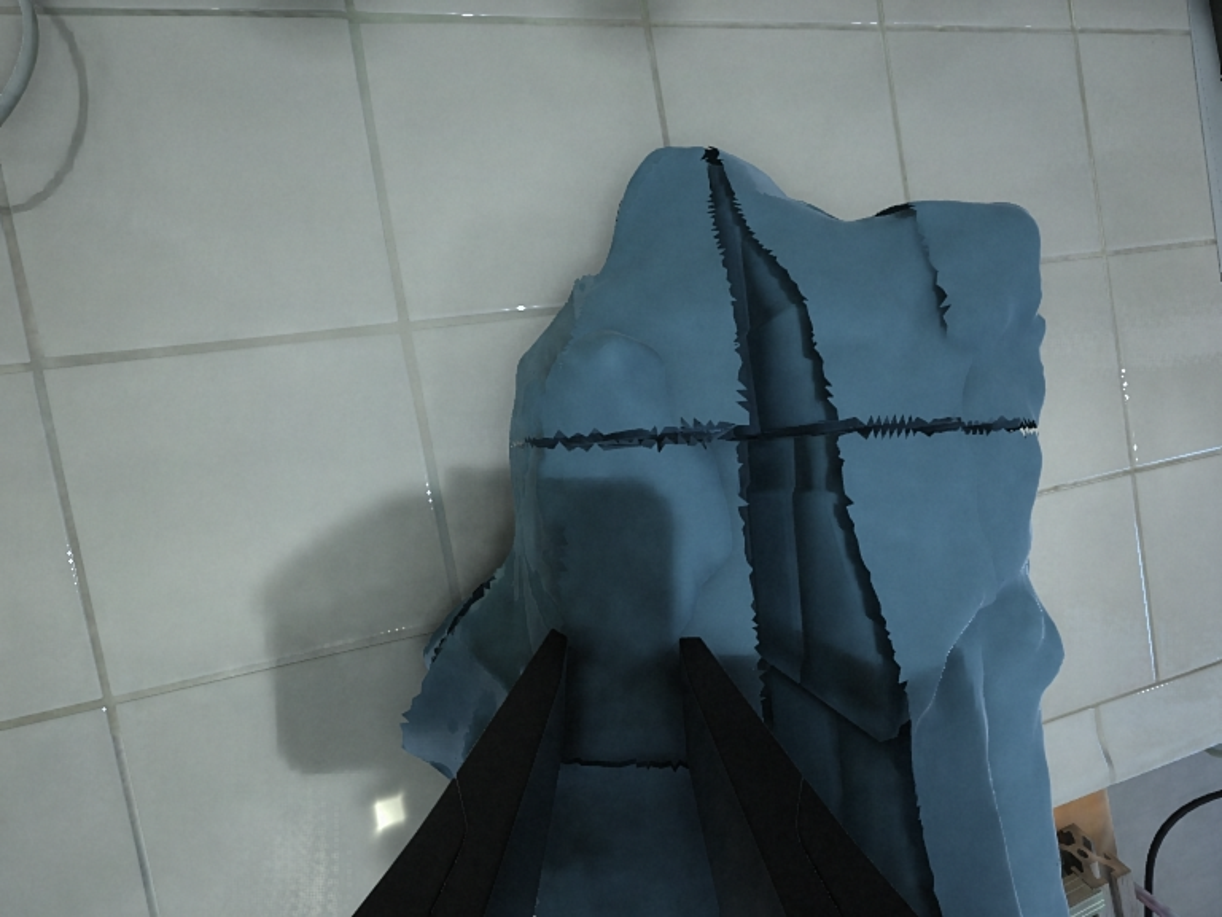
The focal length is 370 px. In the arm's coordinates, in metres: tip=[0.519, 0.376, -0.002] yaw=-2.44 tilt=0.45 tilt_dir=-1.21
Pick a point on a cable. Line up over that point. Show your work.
Cable: at (7, 105)
Going straight down, the gripper lands at: (617, 631)
Gap right in the image: about -0.166 m
Gap up in the image: about 0.141 m
Image right, in the arm's axes = (cos(yaw), sin(yaw)) = (cos(-2.44), sin(-2.44)) = (-0.764, -0.645)
Image up, in the arm's axes = (-sin(yaw), cos(yaw)) = (0.645, -0.764)
Move = gap right * image right + gap up * image up = -0.166 * (-0.764, -0.645) + 0.141 * (0.645, -0.764) = (0.218, -0.001) m
Goal = tip + move = (0.519, 0.376) + (0.218, -0.001) = (0.737, 0.375) m
Distance to move = sqrt(0.218^2 + (-0.001)^2) = 0.218 m
Lined up before moving (within 0.02 m)? 0.218 >= 0.02, so no
